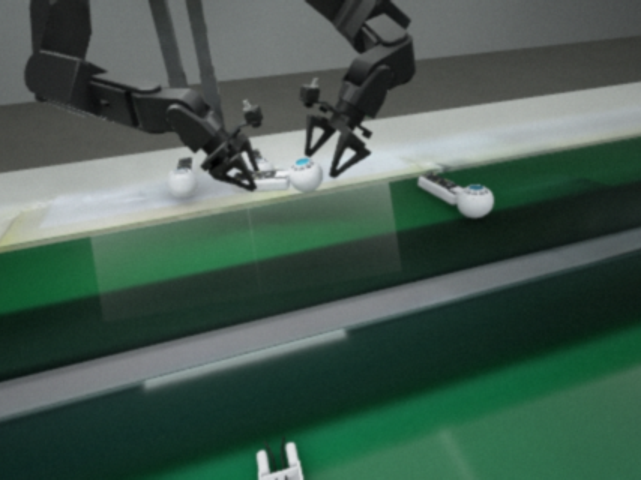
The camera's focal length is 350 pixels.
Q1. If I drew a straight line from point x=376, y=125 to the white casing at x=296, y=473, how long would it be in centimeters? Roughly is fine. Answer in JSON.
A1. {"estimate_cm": 97}

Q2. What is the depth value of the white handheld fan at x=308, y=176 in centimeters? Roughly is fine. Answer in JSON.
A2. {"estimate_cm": 64}

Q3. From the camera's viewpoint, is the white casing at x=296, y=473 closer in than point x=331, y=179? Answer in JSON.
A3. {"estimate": true}

